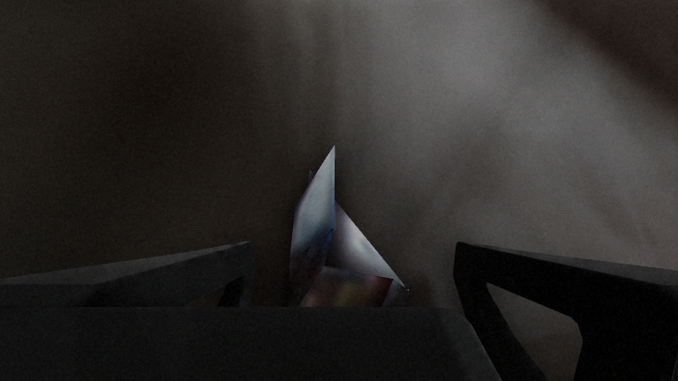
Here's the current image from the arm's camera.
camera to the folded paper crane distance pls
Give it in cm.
13.1 centimetres

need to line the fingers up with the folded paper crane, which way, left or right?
left

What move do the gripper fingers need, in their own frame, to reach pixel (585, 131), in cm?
right: 11.8 centimetres, up: 3.7 centimetres and forward: 6.2 centimetres

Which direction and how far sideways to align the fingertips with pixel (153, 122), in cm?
left: 9.9 centimetres

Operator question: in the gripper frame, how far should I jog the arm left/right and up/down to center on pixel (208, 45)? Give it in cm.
left: 8.0 centimetres and up: 8.1 centimetres

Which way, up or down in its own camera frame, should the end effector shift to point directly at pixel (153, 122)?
up

